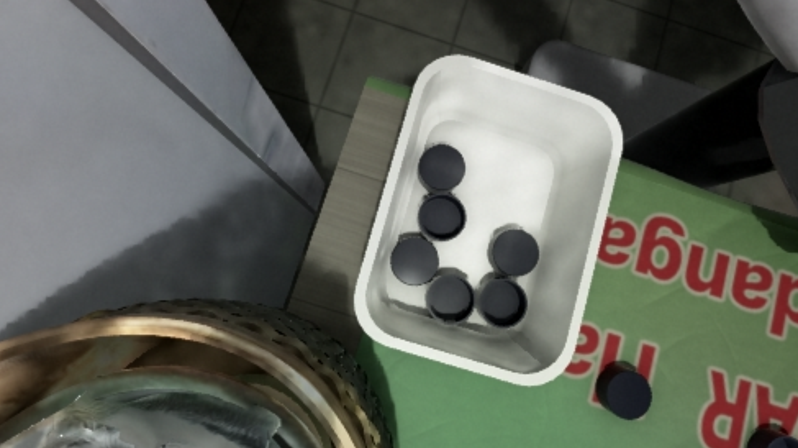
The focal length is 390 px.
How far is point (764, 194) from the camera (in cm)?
114.8
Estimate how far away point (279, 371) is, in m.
0.203
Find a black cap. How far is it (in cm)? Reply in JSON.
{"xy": [500, 310], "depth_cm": 33.3}
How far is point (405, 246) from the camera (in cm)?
31.7
